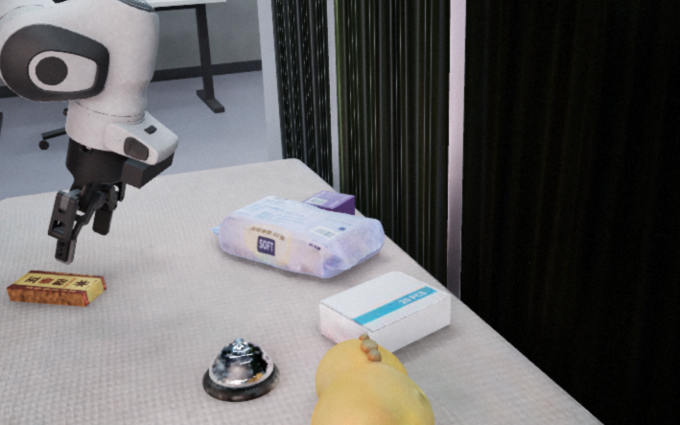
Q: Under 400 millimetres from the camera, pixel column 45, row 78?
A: nope
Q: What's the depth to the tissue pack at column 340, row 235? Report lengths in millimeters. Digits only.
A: 1027
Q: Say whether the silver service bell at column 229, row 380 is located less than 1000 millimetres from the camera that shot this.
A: yep
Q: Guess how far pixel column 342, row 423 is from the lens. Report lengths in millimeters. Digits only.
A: 604
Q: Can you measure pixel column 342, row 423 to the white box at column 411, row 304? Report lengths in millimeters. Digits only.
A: 288
